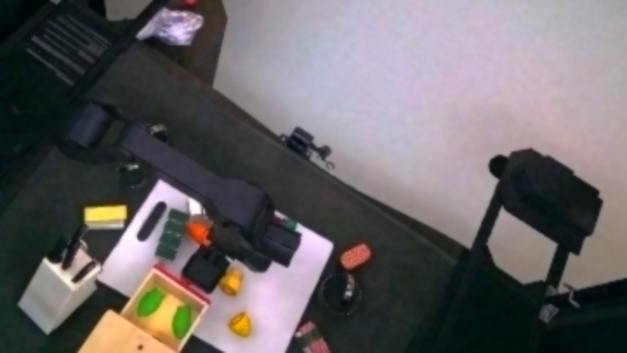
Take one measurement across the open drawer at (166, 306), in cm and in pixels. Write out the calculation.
True size ≈ 11.4 cm
Edges: (139, 288), (196, 326)
Apparent size = √((196 − 139)² + (326 − 288)²) = 69 px
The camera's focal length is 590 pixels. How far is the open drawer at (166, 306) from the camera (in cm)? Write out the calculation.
Depth = focal length × true size ÷ apparent size = 590 × 11.4 ÷ 69 = 97.5 cm
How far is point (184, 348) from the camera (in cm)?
103.1
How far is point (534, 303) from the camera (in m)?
1.19
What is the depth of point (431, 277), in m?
1.17
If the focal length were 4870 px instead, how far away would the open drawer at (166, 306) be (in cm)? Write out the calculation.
Depth = focal length × true size ÷ apparent size = 4870 × 11.4 ÷ 69 = 804.6 cm
